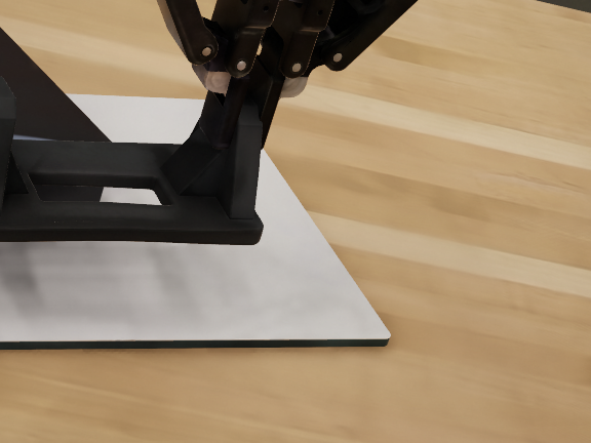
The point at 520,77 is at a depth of 144 cm.
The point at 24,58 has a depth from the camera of 120 cm.
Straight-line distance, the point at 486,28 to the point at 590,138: 12 cm.
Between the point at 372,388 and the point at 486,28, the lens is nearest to the point at 372,388.
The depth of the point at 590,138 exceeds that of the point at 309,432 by 31 cm.
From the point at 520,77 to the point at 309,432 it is 41 cm.
